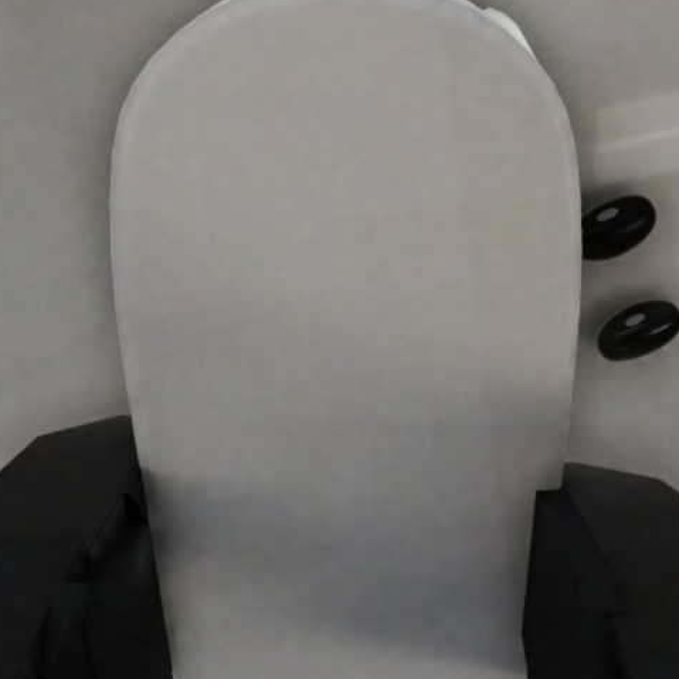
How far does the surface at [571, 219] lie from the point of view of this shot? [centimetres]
6.4 centimetres
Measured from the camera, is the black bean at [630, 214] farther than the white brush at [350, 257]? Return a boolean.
true
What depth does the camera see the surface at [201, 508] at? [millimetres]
76 millimetres
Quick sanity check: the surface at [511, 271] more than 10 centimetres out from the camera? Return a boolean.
false
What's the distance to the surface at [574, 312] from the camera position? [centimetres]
6.7 centimetres
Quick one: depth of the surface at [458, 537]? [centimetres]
7.7 centimetres
